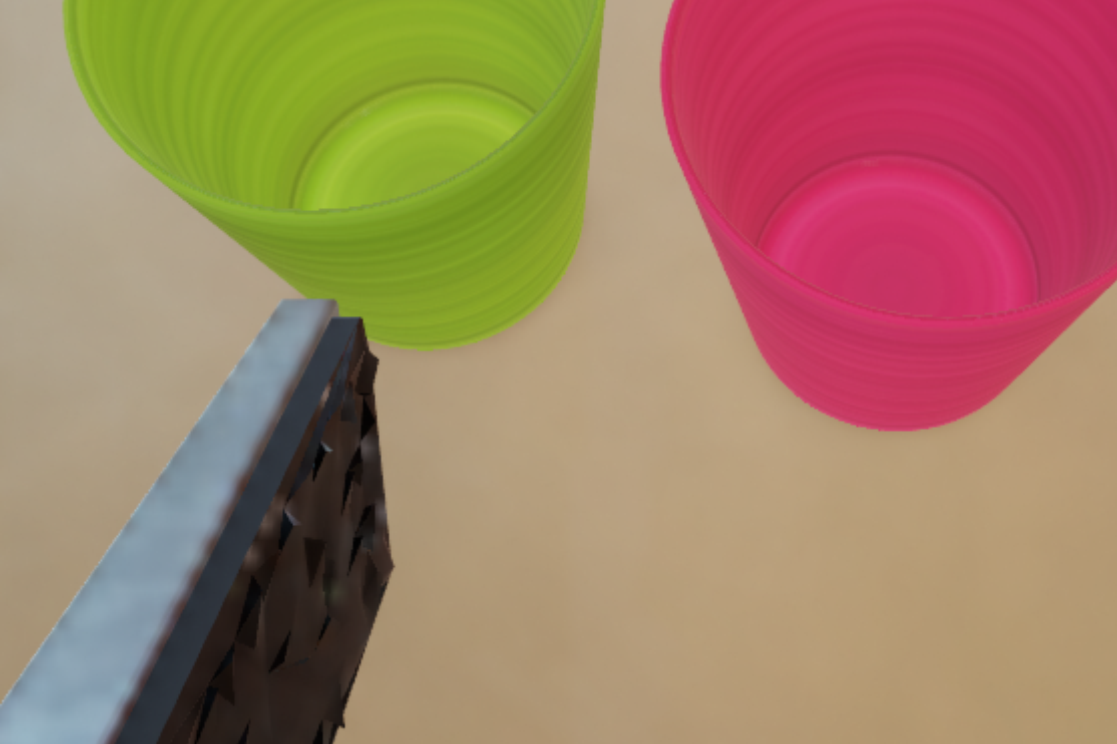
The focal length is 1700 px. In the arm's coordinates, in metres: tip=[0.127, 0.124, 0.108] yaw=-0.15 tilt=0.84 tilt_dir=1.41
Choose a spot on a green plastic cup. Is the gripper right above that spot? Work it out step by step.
Green plastic cup: at (297, 9)
Going straight down, the gripper lands at: (761, 737)
Offset right in the image: about -0.078 m
Offset up in the image: about 0.117 m
Image right, in the arm's axes = (cos(yaw), sin(yaw)) = (cos(-0.15), sin(-0.15)) = (0.989, -0.149)
Image up, in the arm's axes = (-sin(yaw), cos(yaw)) = (0.149, 0.989)
Move = offset right * image right + offset up * image up = -0.078 * (0.989, -0.149) + 0.117 * (0.149, 0.989) = (-0.060, 0.127) m
Target = tip + move = (0.127, 0.124) + (-0.060, 0.127) = (0.067, 0.251) m
Distance to move = sqrt((-0.060)^2 + 0.127^2) = 0.140 m
Lined up (within 0.02 m)? 0.140 >= 0.02, so no
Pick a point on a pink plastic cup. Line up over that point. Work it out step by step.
Pink plastic cup: at (893, 217)
Going straight down, the gripper lands at: (761, 737)
Offset right in the image: about 0.024 m
Offset up in the image: about 0.093 m
Image right, in the arm's axes = (cos(yaw), sin(yaw)) = (cos(-0.15), sin(-0.15)) = (0.989, -0.149)
Image up, in the arm's axes = (-sin(yaw), cos(yaw)) = (0.149, 0.989)
Move = offset right * image right + offset up * image up = 0.024 * (0.989, -0.149) + 0.093 * (0.149, 0.989) = (0.038, 0.088) m
Target = tip + move = (0.127, 0.124) + (0.038, 0.088) = (0.165, 0.212) m
Distance to move = sqrt(0.038^2 + 0.088^2) = 0.096 m
Lined up to begin with (within 0.02 m)? 0.096 >= 0.02, so no
